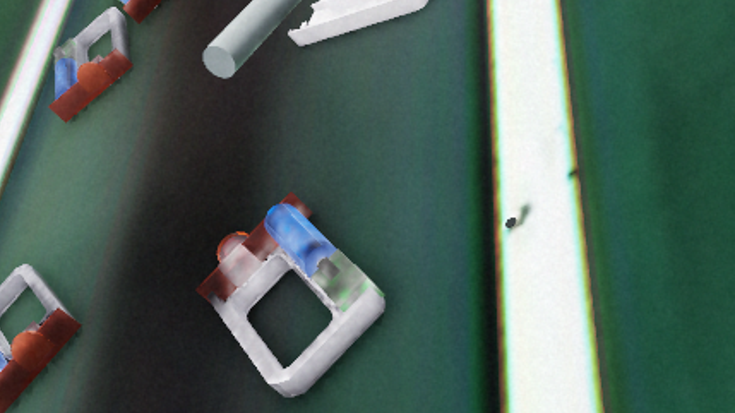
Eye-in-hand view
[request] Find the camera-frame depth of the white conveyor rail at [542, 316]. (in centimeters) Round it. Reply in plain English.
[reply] It's about 43 cm away.
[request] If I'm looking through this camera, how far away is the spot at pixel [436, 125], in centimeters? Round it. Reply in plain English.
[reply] 56 cm from the camera.
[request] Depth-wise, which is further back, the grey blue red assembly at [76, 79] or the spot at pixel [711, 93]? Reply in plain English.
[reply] It's the grey blue red assembly at [76, 79].
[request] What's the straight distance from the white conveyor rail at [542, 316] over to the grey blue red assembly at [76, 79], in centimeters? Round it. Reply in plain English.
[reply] They're about 53 cm apart.
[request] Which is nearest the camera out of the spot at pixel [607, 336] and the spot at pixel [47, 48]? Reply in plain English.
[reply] The spot at pixel [607, 336] is the nearer one.
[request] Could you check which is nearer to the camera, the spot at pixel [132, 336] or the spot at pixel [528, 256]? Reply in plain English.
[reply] It's the spot at pixel [528, 256].
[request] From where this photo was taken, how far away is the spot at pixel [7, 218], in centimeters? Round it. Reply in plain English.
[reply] Close to 81 cm.
